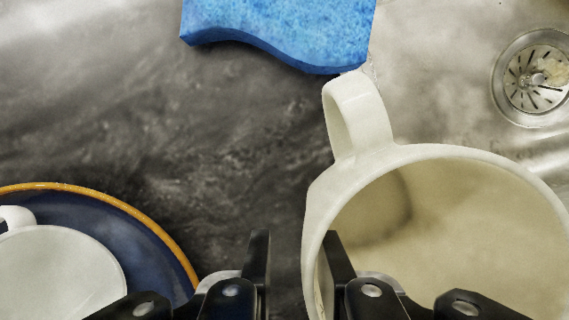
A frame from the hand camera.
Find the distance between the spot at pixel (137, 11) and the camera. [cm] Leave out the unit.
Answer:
18.9
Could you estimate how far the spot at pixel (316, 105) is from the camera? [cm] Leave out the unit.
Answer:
19.4
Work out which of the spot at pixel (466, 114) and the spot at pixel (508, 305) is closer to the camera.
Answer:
spot at pixel (508, 305)
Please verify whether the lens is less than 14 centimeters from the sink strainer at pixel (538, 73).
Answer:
no
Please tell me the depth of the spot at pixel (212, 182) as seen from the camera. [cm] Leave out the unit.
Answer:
20.3
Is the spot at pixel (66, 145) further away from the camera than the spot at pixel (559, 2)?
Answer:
no
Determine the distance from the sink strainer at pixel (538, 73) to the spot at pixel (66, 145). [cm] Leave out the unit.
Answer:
49.9
